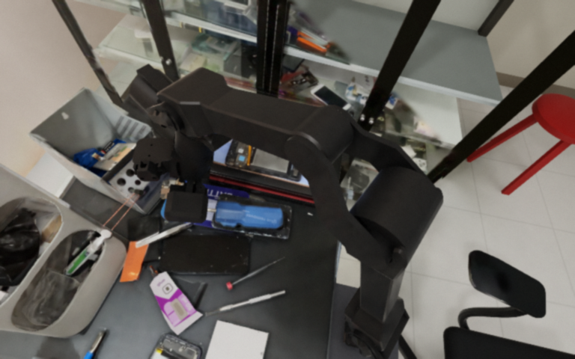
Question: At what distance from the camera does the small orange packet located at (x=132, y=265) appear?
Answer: Around 52.3 cm

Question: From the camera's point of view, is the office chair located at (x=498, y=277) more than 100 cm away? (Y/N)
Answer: N

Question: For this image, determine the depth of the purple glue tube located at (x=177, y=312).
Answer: Around 48.7 cm

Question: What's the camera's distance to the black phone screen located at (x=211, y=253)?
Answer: Around 55.3 cm

